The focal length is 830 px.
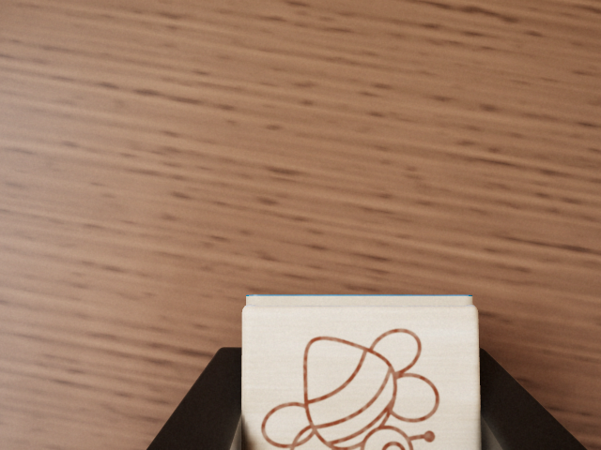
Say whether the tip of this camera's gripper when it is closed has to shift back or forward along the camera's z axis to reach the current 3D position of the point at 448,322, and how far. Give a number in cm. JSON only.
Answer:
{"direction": "back", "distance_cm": 1.8}

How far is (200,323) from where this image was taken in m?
0.155

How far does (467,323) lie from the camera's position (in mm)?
104

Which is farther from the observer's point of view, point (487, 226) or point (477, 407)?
point (487, 226)

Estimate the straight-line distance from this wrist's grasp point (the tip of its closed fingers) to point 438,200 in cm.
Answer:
5.0

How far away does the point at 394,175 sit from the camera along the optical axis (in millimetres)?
158

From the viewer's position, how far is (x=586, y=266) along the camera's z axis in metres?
0.157

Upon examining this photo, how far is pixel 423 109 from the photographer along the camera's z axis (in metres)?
0.160

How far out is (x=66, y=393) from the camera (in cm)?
15.3

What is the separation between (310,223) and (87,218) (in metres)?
0.042

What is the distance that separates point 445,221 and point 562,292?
2.5 cm

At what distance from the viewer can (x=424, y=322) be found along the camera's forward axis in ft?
0.341

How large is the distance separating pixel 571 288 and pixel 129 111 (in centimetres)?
9.0

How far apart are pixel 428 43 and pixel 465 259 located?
0.042 metres

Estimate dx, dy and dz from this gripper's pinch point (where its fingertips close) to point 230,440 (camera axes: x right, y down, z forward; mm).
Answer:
(-13, 3, -25)

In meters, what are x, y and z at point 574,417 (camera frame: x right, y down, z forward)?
(0.050, 0.035, 0.154)

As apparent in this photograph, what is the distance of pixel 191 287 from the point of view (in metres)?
0.155

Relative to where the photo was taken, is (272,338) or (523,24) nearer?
(272,338)

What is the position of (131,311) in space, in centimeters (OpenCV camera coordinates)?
(-3.1, 1.6, 15.4)

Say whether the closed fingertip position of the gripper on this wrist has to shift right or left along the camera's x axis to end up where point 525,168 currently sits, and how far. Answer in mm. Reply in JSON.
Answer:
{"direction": "right", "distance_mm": 38}

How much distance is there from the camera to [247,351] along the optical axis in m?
0.103

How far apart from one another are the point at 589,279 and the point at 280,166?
0.202ft

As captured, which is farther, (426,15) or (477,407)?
(426,15)

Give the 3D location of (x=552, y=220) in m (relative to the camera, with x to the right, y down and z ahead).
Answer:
(0.048, -0.001, 0.158)

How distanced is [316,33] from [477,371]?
8.2 centimetres
